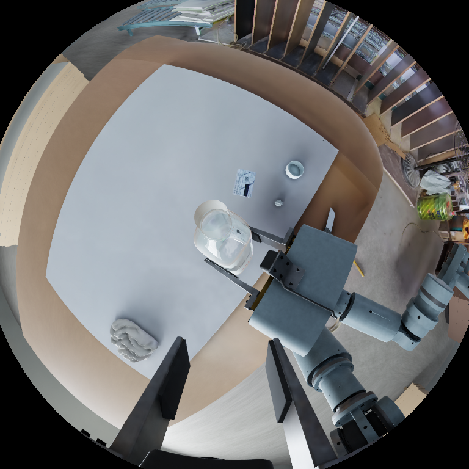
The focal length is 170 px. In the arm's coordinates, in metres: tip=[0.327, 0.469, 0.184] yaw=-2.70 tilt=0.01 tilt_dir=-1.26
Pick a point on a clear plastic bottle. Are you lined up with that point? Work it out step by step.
Clear plastic bottle: at (227, 234)
Going straight down, the gripper lands at: (232, 268)
Error right in the picture ~ -0.002 m
Error up in the picture ~ 0.082 m
Picture right, in the arm's axes = (cos(yaw), sin(yaw)) = (cos(-2.70), sin(-2.70)) = (-0.904, -0.427)
Picture up, in the arm's axes = (-sin(yaw), cos(yaw)) = (0.427, -0.904)
Move = error right * picture right + error up * picture up = -0.002 * (-0.904, -0.427) + 0.082 * (0.427, -0.904) = (0.037, -0.073) m
Goal = tip + move = (0.327, 0.469) + (0.037, -0.073) = (0.364, 0.396) m
Distance to move = sqrt(0.037**2 + (-0.073)**2) = 0.082 m
Lined up (within 0.02 m)? 0.082 >= 0.02, so no
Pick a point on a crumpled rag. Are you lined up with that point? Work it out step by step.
Crumpled rag: at (130, 342)
Going straight down, the gripper lands at: (232, 268)
Error right in the picture ~ -0.270 m
Error up in the picture ~ -0.214 m
Picture right, in the arm's axes = (cos(yaw), sin(yaw)) = (cos(-2.70), sin(-2.70)) = (-0.904, -0.427)
Picture up, in the arm's axes = (-sin(yaw), cos(yaw)) = (0.427, -0.904)
Move = error right * picture right + error up * picture up = -0.270 * (-0.904, -0.427) + (-0.214) * (0.427, -0.904) = (0.153, 0.309) m
Goal = tip + move = (0.327, 0.469) + (0.153, 0.309) = (0.480, 0.778) m
Distance to move = sqrt(0.153**2 + 0.309**2) = 0.345 m
Lined up (within 0.02 m)? 0.345 >= 0.02, so no
